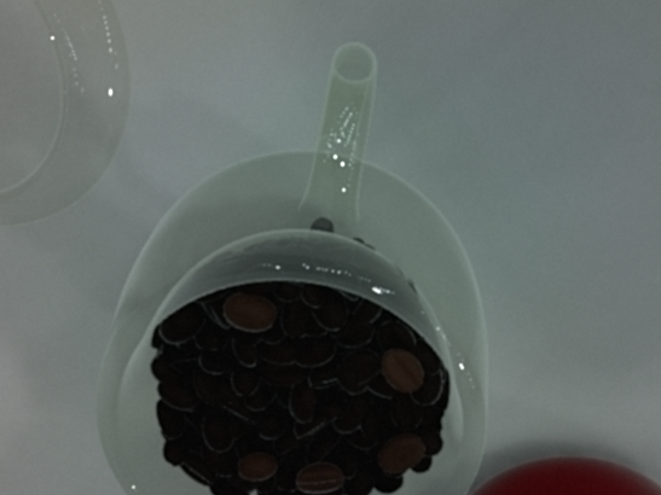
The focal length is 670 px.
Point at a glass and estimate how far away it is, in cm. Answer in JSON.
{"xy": [363, 229], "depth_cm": 13.8}
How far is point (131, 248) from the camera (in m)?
0.210
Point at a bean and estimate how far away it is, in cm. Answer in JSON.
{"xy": [390, 456], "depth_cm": 15.8}
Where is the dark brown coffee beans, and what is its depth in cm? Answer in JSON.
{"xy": [295, 359], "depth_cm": 15.5}
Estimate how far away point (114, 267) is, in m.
0.213
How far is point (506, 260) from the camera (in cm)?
20.5
